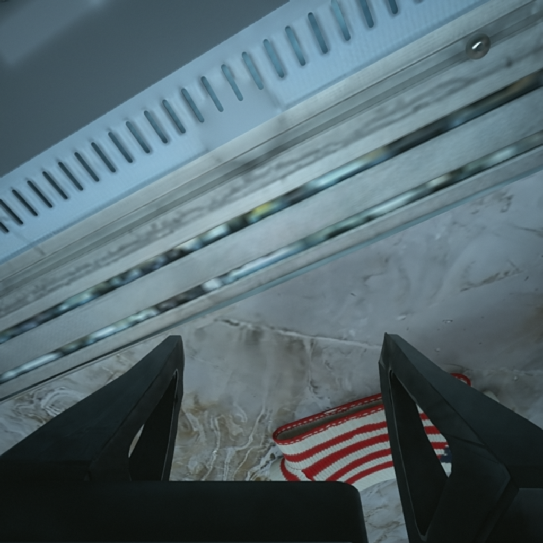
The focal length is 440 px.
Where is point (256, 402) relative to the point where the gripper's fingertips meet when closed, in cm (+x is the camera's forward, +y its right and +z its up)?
(18.0, -1.5, -7.2)

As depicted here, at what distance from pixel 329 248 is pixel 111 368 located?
179 mm

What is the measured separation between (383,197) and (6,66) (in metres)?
0.193

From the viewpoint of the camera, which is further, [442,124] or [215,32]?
[442,124]

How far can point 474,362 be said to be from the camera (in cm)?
31.3

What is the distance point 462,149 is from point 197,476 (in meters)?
0.338

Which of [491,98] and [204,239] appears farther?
[204,239]

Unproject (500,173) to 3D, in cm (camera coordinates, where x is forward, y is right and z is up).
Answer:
(23.4, 12.1, 5.2)

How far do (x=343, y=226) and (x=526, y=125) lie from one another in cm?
10.4

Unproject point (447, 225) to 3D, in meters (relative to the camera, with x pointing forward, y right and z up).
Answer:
(0.252, 0.100, 0.026)

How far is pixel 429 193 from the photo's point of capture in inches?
9.71

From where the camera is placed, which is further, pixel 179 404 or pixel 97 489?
pixel 179 404

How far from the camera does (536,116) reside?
218 mm

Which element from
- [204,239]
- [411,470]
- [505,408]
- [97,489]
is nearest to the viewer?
[97,489]

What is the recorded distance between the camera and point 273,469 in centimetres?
36.1

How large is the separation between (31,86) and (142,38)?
2.28 inches

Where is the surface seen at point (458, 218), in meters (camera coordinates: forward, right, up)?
(0.249, 0.106, 0.030)

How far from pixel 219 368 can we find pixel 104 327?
83 millimetres

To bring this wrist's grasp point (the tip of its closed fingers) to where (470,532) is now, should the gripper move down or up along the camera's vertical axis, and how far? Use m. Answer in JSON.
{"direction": "down", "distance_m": 0.027}

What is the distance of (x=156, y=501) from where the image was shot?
75mm

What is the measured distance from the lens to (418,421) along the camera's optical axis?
14.0 centimetres

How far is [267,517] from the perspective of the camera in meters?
0.073

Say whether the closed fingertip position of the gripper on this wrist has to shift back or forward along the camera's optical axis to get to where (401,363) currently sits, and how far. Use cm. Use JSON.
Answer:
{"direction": "back", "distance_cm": 2.2}

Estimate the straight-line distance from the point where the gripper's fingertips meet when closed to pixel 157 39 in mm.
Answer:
144

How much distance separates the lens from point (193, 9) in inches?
7.37

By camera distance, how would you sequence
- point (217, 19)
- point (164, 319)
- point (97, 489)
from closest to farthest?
1. point (97, 489)
2. point (217, 19)
3. point (164, 319)

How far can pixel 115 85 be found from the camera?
0.204 metres
